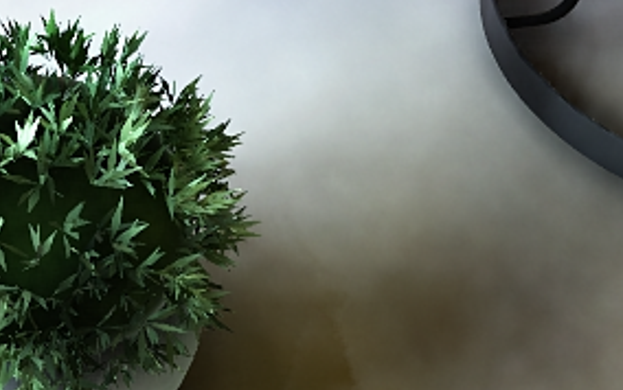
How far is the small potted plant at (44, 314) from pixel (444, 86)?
It's about 22.0 centimeters.

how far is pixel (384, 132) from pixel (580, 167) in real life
roughly 6.5 centimeters

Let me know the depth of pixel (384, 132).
It's 55.4 centimeters away.

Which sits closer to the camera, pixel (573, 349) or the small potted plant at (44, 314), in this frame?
Looks like the small potted plant at (44, 314).

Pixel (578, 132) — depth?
Around 55.1 centimeters.

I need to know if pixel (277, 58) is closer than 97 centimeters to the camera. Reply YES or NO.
YES.

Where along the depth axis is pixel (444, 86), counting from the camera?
Maybe 57.2 centimeters.

